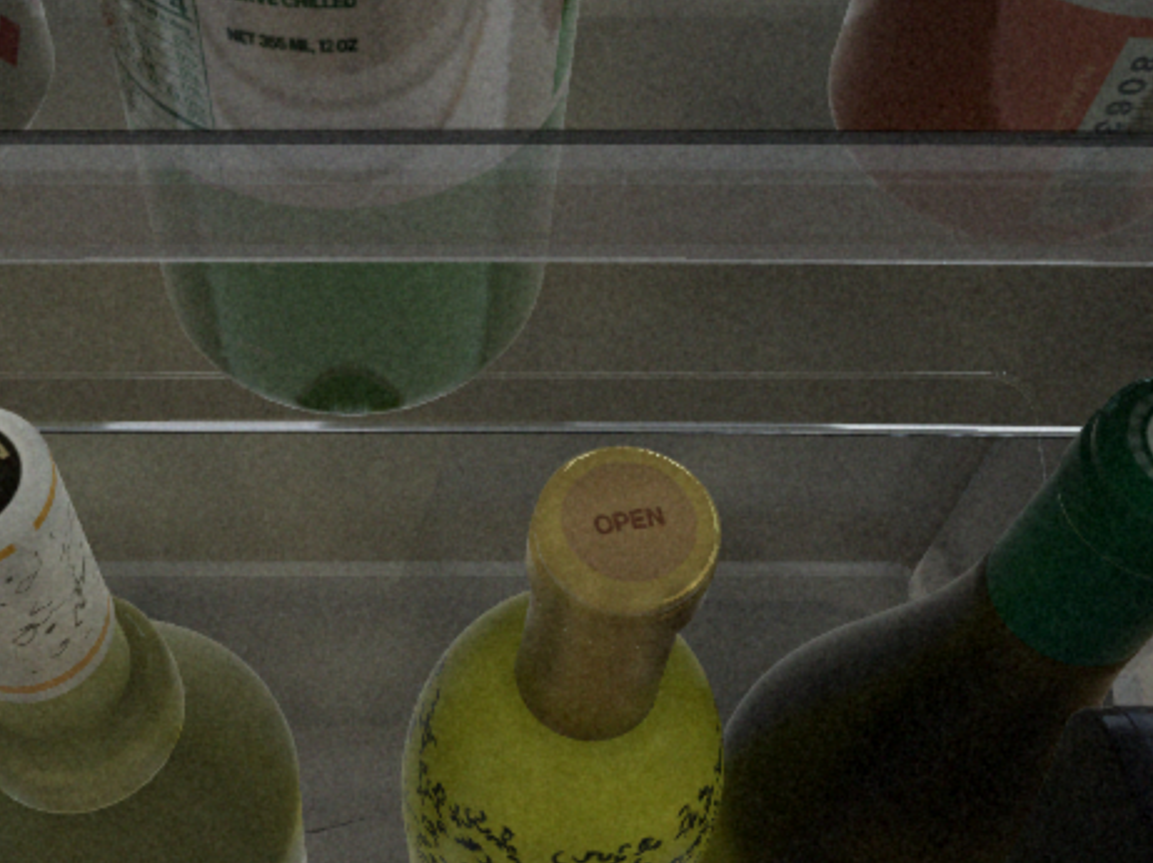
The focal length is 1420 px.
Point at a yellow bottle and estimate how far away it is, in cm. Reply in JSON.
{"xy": [535, 727], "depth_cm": 26.6}
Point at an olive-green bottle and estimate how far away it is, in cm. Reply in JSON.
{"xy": [81, 814], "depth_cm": 28.7}
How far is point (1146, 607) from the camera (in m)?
0.22
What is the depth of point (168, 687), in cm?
28.1
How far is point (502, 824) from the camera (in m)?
0.28
